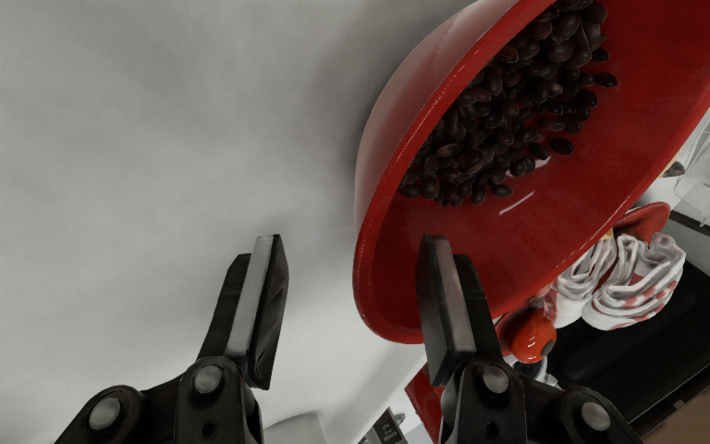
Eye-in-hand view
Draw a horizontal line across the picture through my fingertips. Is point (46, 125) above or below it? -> Point (46, 125) appears above the fingertips in the picture.
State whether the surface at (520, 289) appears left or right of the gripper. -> I'd say right.
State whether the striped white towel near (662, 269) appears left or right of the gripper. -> I'd say right.
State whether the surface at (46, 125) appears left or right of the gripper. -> I'd say left.
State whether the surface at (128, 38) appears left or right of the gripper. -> I'd say left.
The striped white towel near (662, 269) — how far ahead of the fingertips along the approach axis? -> About 12.1 cm, forward only.
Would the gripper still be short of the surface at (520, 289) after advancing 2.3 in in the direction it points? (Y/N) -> N.
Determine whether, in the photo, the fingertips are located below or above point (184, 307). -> In the photo, the fingertips are above point (184, 307).
